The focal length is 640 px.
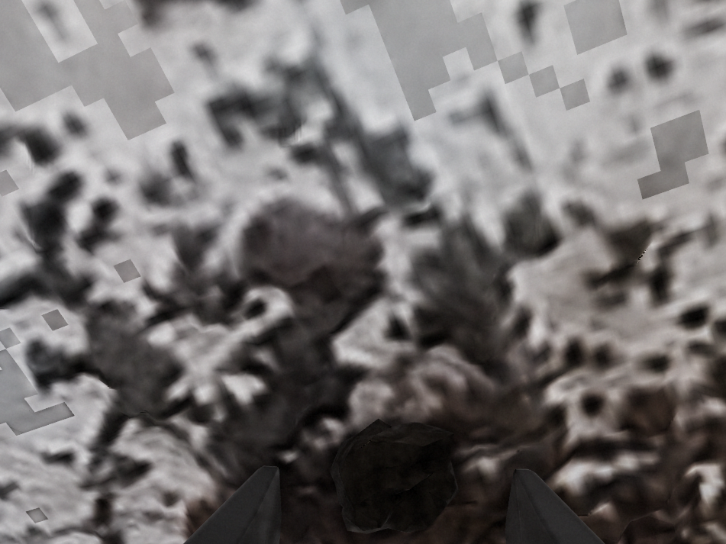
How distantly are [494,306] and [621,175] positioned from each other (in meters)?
0.026

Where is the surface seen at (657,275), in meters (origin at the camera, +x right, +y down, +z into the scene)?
(0.045, 0.001, 0.097)

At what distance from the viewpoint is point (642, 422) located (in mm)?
105

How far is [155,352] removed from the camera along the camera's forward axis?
0.352 feet

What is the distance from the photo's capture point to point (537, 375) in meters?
0.103

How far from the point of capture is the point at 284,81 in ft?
0.284

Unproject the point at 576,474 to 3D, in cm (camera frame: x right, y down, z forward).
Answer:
(3.8, 3.6, 11.3)

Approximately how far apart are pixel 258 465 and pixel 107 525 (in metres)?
0.038

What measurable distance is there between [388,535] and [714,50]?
0.093 metres

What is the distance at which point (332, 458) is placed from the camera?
112 millimetres

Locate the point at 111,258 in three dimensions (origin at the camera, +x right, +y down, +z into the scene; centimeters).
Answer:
(-4.0, -0.2, 10.1)

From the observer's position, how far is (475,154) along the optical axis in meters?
0.091

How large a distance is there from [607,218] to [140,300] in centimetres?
7.4

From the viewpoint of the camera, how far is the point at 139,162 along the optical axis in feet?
0.309

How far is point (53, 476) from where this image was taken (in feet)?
0.401

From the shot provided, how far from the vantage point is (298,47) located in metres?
0.086

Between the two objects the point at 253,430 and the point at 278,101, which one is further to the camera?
the point at 253,430

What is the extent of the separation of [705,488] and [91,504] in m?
0.113

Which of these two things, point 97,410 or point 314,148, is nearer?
point 314,148

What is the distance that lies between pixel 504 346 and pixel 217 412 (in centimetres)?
5.0
